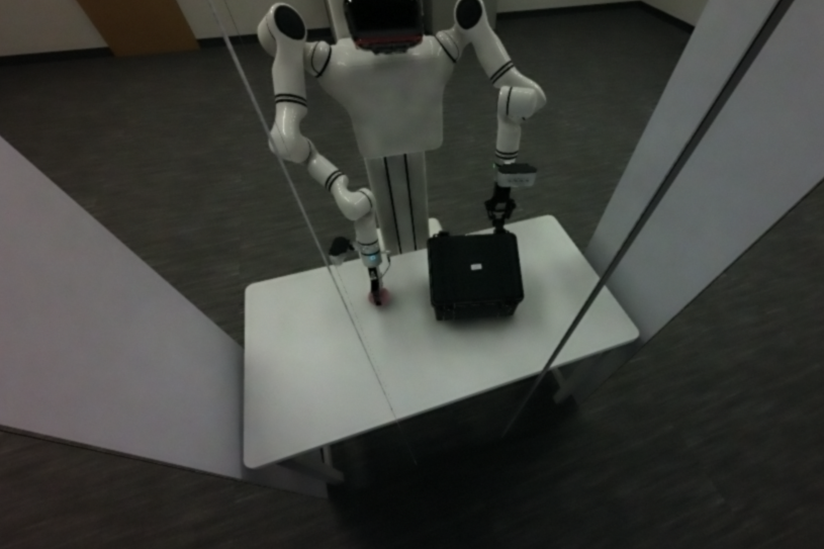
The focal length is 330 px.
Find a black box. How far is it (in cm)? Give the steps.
Pixel: (471, 262)
Opposite edges: (428, 275), (520, 265)
Size in the image = sqrt((520 - 428)^2 + (275 - 265)^2) = 93 px
True size: about 27.3 cm
Distance from the camera = focal length * true size / size in the image = 330 * 27.3 / 93 = 96.9 cm
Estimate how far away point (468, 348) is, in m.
0.99
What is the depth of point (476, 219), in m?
2.40
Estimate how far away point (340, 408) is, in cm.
88.5
